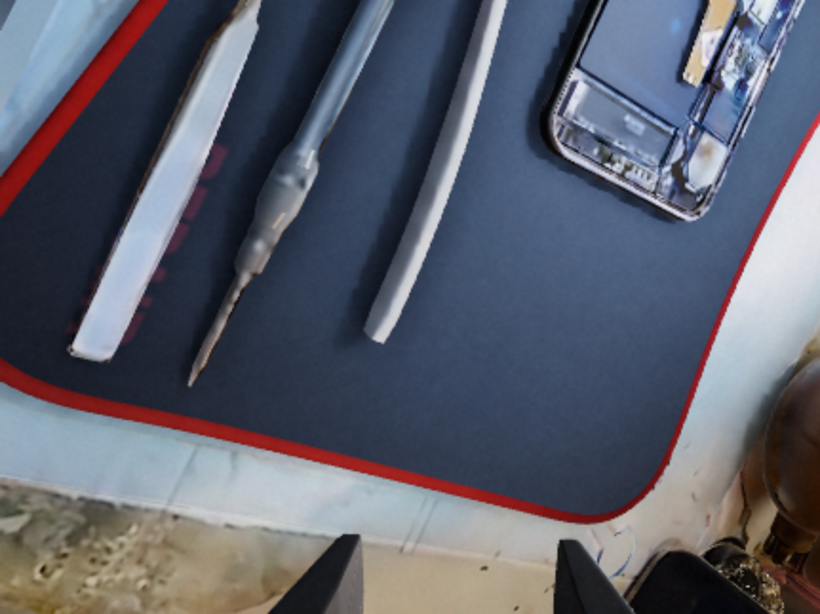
- Going 10 centimeters along the direction the fingers point: short of the tan flex cable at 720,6 still?
(A) Yes (B) No
- A
- Could you say whether the white toothbrush or the red capped screwdriver at 297,168 is closer to the end effector tips?
(A) the red capped screwdriver (B) the white toothbrush
- A
- In gripper coordinates, how is the steel tweezers offset from the fingertips?
(A) left 6.5 centimeters, down 4.4 centimeters, forward 6.8 centimeters (B) right 6.5 centimeters, up 4.4 centimeters, forward 6.8 centimeters (C) right 6.5 centimeters, down 4.4 centimeters, forward 6.8 centimeters (D) left 6.5 centimeters, up 4.4 centimeters, forward 6.8 centimeters
- D
- Fingers closer to the surface at 417,483 or the opened phone at 642,29?
(A) the surface at 417,483 (B) the opened phone at 642,29
- A
- How far does the TCP still need to travel forward to reach the level of the surface at 666,200?
(A) 21.5 centimeters (B) 14.0 centimeters (C) 9.1 centimeters (D) 33.0 centimeters
- B
- Is the surface at 680,175 within a radius of 40 centimeters around the gripper fingertips?
(A) Yes (B) No
- A
